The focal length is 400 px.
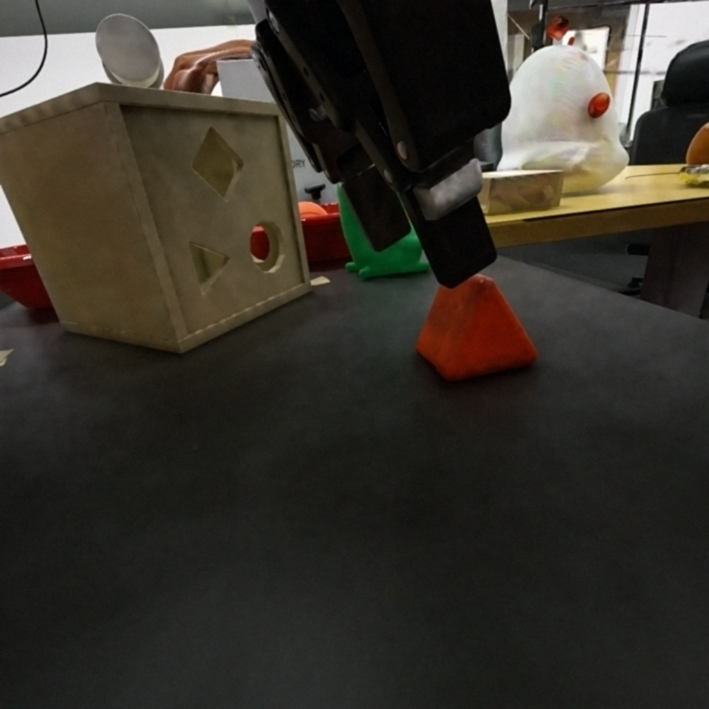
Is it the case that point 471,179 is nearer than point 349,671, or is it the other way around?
point 349,671

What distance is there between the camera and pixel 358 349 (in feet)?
0.745

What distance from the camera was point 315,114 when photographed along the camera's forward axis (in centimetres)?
16.9

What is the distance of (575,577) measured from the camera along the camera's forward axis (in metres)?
0.094

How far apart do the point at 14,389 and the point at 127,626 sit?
191mm

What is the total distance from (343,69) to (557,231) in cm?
40.7

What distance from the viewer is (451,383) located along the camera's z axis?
0.182 meters

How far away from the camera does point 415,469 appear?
0.437ft

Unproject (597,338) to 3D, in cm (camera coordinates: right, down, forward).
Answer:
(12.6, -0.8, 20.9)

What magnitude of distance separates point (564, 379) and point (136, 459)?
0.583 ft

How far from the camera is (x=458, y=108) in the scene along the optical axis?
0.093m

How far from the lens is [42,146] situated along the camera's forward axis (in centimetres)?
22.8

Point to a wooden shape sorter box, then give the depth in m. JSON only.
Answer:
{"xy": [144, 234], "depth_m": 0.215}

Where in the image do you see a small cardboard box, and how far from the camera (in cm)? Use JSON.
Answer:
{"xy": [496, 184], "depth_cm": 47.7}

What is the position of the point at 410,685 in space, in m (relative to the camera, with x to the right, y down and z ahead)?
(0.011, 0.064, 0.078)

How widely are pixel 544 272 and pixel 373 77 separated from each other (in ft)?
0.934

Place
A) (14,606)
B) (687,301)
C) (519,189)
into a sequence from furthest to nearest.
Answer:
(687,301) > (519,189) > (14,606)

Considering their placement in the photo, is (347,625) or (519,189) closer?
(347,625)

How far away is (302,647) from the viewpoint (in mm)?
86

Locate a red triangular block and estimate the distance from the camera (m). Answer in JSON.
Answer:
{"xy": [466, 317], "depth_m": 0.174}
